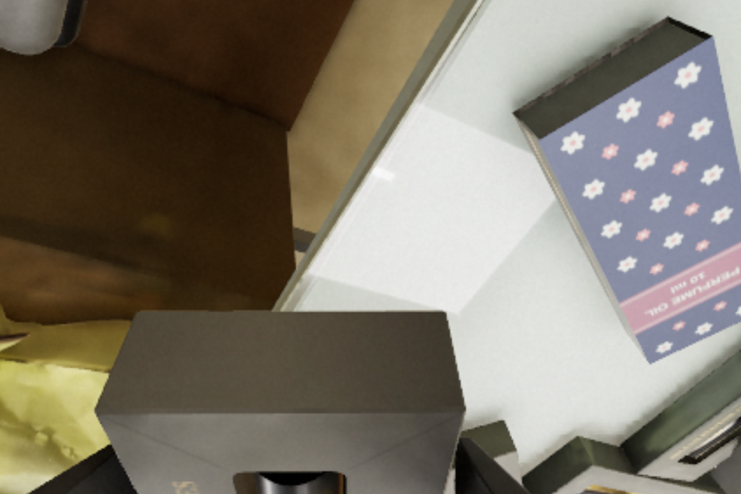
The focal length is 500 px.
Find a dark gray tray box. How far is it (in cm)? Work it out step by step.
Position in the image: (179, 386)
Endpoints: (103, 428), (462, 425)
Span in the image = sqrt((462 - 103)^2 + (428 - 425)^2) = 359 px
True span: about 5.7 cm
Distance = focal length * true span / span in the image = 500 * 5.7 / 359 = 7.9 cm
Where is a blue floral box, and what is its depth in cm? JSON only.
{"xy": [689, 228], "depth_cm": 20.3}
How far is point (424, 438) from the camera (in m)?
0.083
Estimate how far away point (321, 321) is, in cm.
9.2
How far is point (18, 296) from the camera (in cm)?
52.5
